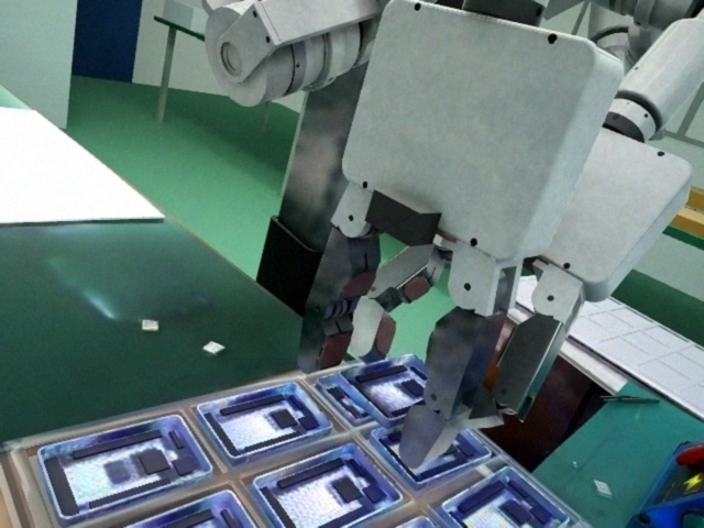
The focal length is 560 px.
Query: So how far is the shallow rectangular casing at (x=74, y=493) from the white sheet at (x=28, y=145)?
Result: The real-world distance between the shallow rectangular casing at (x=74, y=493) and the white sheet at (x=28, y=145) is approximately 30.3 in.
Query: How far are point (x=376, y=298) and point (x=48, y=256) from each other?
Result: The straight-line distance between point (x=376, y=298) and point (x=48, y=256) is 16.0 in.
Query: What's the distance to the white sheet at (x=28, y=145) from the camera position?
Result: In camera coordinates, the white sheet at (x=28, y=145) has a depth of 37.0 in.
